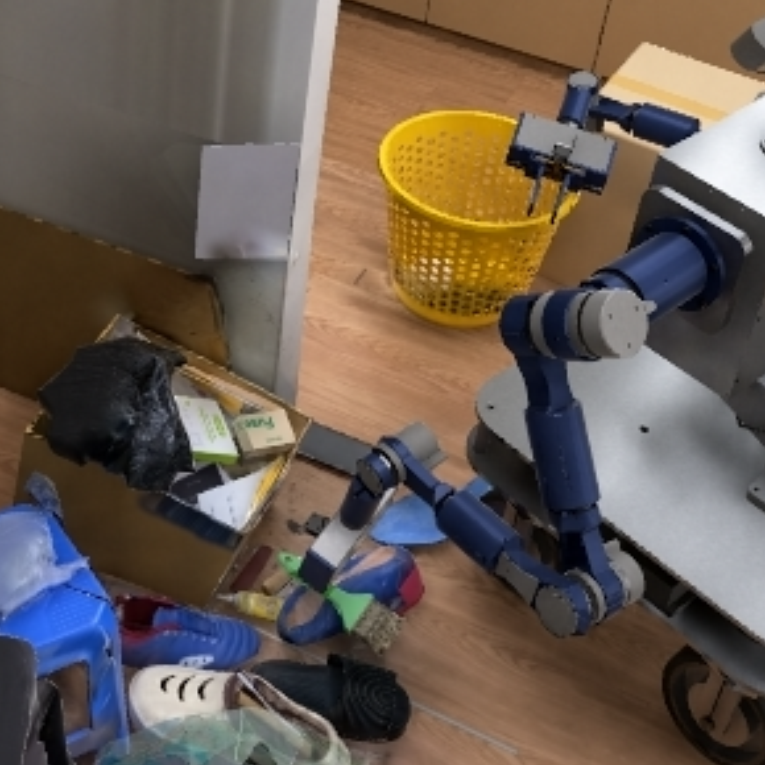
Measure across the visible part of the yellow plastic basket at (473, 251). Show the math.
Real size ≈ 39.2 cm
Opposite edges: (406, 303), (509, 118)
Size in the image = sqrt((509 - 406)^2 + (303 - 118)^2) = 212 px
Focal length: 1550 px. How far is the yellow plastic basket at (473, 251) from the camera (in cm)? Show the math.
Distance from the camera = focal length * real size / size in the image = 1550 * 39.2 / 212 = 286.6 cm
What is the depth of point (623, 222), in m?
2.754
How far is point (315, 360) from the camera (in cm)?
269.6
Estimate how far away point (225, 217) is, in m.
2.189
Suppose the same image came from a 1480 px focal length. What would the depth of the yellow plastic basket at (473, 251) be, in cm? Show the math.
Distance from the camera = focal length * real size / size in the image = 1480 * 39.2 / 212 = 273.7 cm
